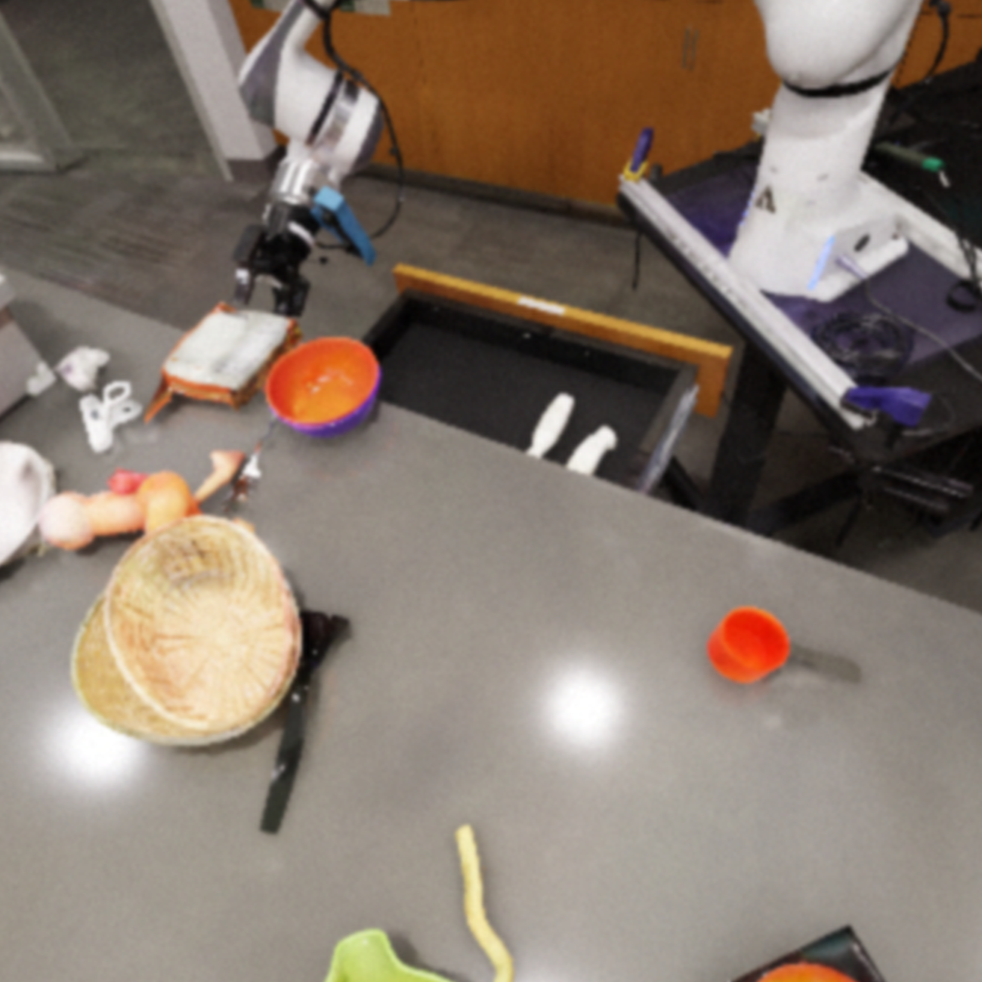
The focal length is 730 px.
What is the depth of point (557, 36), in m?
2.047
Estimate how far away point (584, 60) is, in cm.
205.7
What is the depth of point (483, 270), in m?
2.463
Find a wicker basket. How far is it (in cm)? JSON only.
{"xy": [202, 634], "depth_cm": 73.7}
